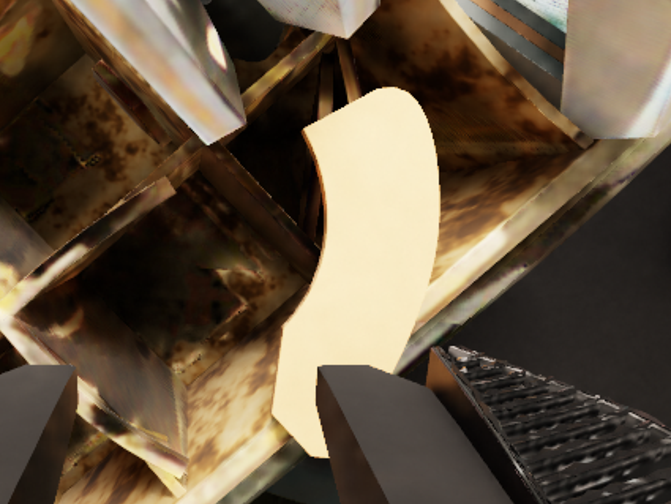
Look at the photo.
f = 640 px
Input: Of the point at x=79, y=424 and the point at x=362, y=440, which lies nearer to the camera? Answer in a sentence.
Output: I'd say the point at x=362, y=440.
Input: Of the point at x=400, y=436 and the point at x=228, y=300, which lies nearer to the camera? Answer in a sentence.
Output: I'd say the point at x=400, y=436.
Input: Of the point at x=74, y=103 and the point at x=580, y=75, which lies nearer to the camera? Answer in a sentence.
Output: I'd say the point at x=580, y=75.
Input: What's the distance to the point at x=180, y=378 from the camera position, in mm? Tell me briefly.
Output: Looks like 275 mm.
